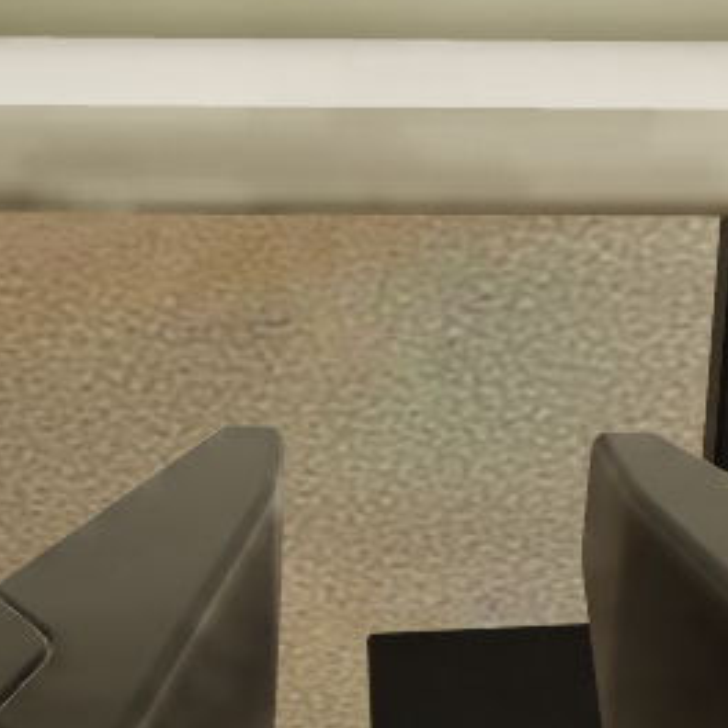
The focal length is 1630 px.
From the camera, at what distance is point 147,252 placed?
908 mm

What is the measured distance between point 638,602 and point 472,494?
897mm

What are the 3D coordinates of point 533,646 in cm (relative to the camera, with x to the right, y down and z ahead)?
(8.7, 14.4, 82.4)

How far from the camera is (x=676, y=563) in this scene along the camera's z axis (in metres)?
0.088

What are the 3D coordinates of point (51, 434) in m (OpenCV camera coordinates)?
(-0.185, 0.042, 0.963)

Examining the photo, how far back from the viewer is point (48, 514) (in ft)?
3.246

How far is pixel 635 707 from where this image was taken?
0.314 feet

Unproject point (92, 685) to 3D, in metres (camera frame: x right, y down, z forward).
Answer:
(-0.011, 0.013, 0.066)

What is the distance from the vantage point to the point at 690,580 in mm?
86

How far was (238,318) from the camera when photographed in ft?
3.046

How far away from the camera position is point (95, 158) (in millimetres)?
70

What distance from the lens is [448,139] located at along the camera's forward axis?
0.069 m

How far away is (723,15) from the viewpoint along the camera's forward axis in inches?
2.99

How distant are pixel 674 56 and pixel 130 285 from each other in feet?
2.807
